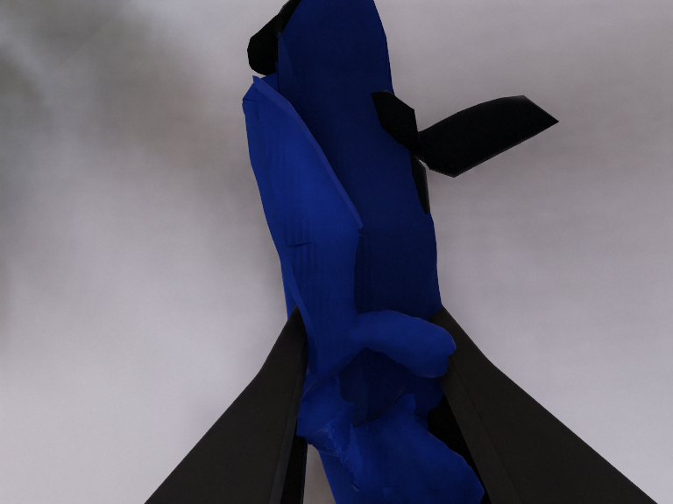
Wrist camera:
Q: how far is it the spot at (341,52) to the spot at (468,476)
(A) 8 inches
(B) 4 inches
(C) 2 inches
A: (B) 4 inches
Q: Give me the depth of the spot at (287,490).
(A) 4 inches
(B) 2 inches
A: (A) 4 inches
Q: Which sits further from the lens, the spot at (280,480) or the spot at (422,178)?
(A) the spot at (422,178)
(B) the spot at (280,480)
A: (A) the spot at (422,178)
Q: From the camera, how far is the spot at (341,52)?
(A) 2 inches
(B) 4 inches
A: (B) 4 inches
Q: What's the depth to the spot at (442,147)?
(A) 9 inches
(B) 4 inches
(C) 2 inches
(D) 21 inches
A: (B) 4 inches
